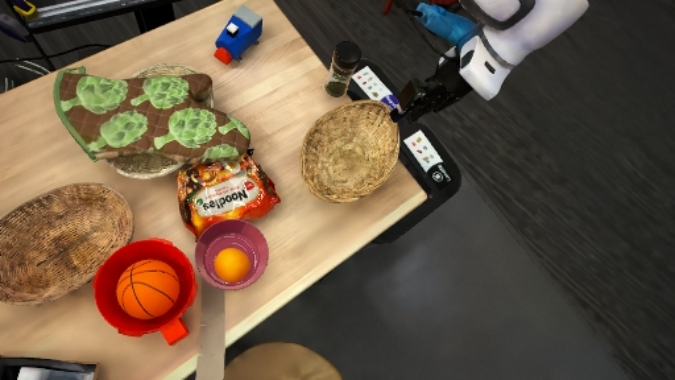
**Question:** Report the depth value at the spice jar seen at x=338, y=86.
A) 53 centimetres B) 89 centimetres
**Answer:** B)

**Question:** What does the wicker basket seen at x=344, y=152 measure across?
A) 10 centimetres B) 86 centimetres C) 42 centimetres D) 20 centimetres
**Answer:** D)

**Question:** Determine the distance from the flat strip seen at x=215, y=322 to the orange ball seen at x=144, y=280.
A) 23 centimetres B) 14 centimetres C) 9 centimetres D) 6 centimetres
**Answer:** B)

